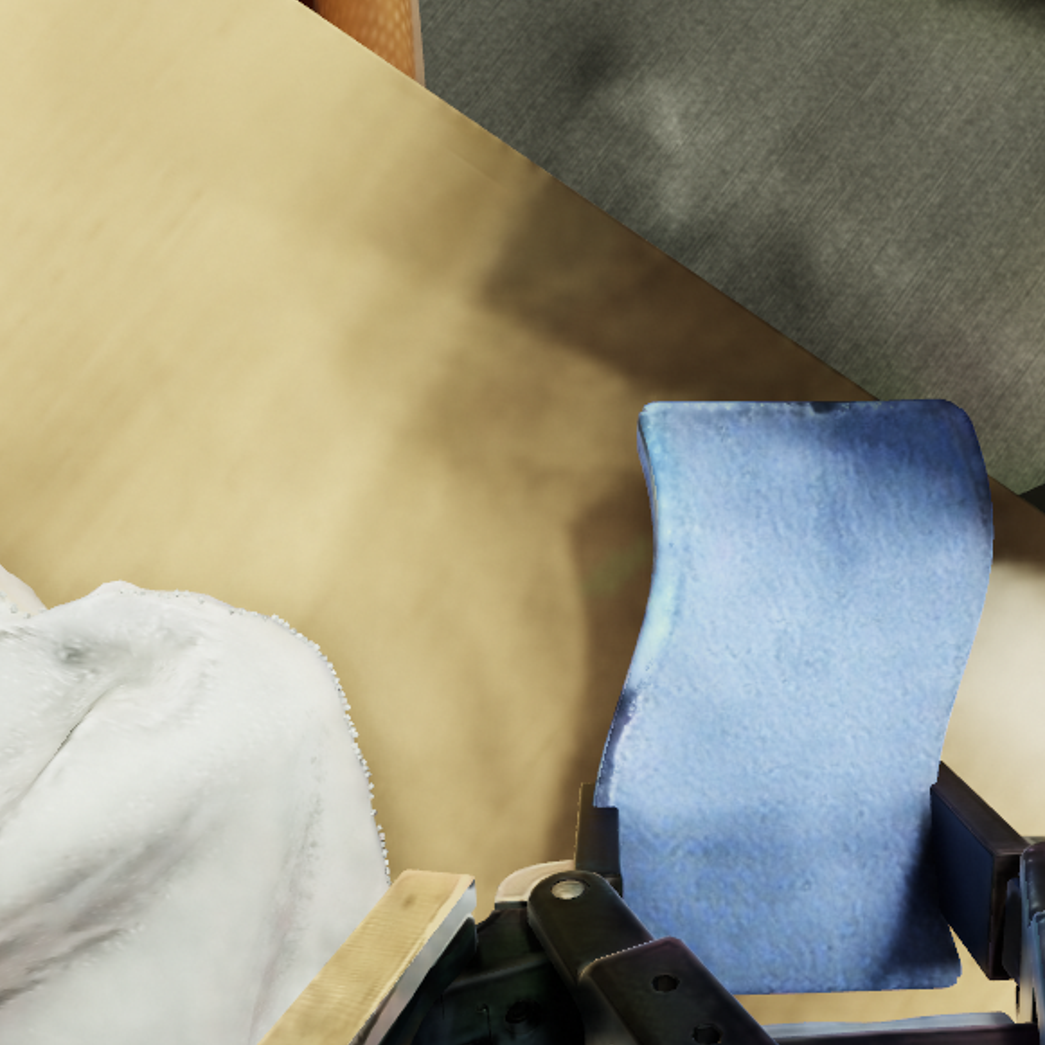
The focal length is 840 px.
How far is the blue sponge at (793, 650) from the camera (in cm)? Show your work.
Physical size ≈ 10.6 cm
Edges: (769, 994), (812, 401)
Apparent size = √((812 − 769)² + (994 − 401)²) = 595 px
Distance = focal length × physical size / apparent size = 840 × 10.6 / 595 = 15.0 cm
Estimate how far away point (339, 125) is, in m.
0.211
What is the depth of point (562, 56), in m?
1.007
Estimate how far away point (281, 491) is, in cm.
20.3
